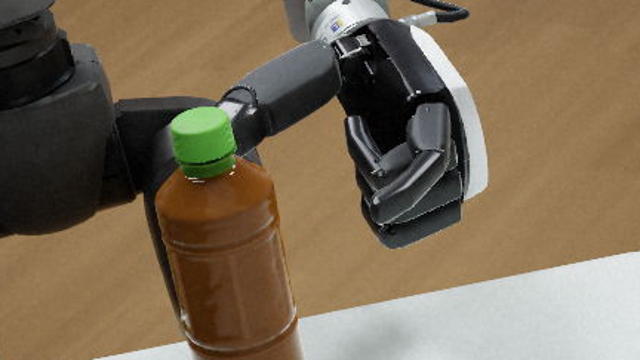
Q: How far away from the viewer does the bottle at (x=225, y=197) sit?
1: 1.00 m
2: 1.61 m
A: 1
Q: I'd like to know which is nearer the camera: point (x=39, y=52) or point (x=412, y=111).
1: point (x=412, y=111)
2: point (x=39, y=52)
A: 1
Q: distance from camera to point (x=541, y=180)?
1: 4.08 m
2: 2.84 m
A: 2
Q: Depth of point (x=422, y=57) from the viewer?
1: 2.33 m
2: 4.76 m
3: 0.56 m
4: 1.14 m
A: 4
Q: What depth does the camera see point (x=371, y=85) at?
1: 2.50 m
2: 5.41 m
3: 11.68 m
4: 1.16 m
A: 4
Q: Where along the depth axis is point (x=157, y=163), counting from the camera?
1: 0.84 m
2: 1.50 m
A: 2
